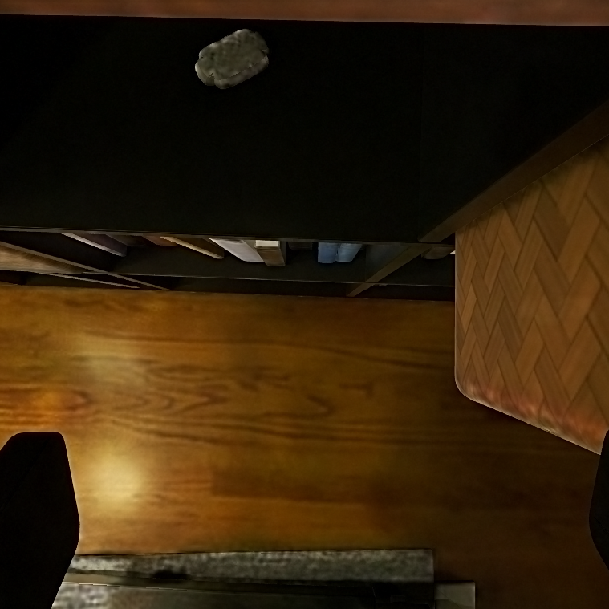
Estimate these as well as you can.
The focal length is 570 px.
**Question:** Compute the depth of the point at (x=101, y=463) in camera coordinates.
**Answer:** Looking through the camera, the point at (x=101, y=463) is about 113.1 cm away.

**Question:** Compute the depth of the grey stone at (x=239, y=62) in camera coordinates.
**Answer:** Looking through the camera, the grey stone at (x=239, y=62) is about 39.5 cm away.

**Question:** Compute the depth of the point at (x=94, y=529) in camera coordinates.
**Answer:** Looking through the camera, the point at (x=94, y=529) is about 112.6 cm away.

